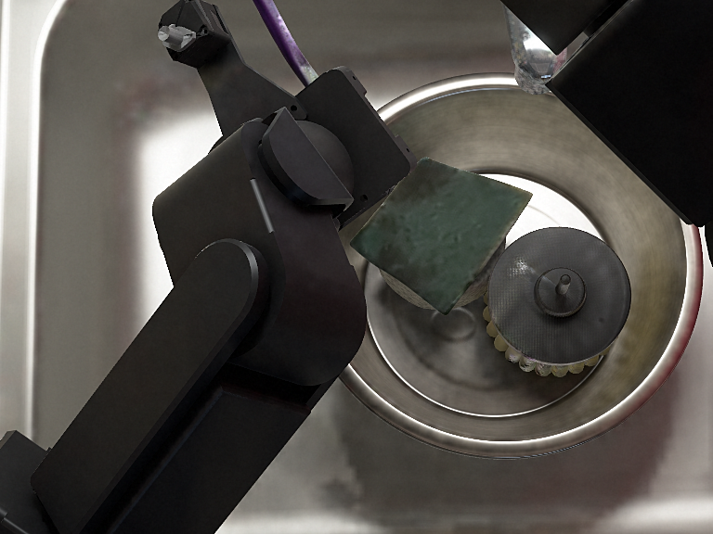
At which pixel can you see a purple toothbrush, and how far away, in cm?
[296,56], 81.5 cm

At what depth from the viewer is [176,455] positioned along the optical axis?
60.8cm

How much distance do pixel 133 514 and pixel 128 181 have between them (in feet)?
1.363

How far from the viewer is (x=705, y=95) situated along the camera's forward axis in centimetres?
49.5

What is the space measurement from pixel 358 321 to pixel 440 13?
1.332ft

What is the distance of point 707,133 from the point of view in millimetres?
502

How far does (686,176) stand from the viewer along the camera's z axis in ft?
1.690

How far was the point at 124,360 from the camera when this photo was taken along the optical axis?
2.045ft

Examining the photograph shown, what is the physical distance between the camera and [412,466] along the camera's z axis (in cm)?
94.7

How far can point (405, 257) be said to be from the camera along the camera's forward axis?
3.061ft

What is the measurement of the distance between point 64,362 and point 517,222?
0.322m

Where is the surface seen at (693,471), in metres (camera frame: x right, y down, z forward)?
(0.220, 0.133, 0.942)

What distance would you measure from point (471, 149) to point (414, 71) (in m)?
0.075

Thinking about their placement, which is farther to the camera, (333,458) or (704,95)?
(333,458)

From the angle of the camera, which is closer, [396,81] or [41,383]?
[41,383]

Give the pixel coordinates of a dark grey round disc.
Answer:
[557, 281]

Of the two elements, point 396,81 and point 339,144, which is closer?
point 339,144

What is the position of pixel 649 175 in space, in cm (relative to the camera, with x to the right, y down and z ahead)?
(10.6, -3.3, 52.2)

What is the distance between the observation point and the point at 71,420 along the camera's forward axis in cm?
87.9
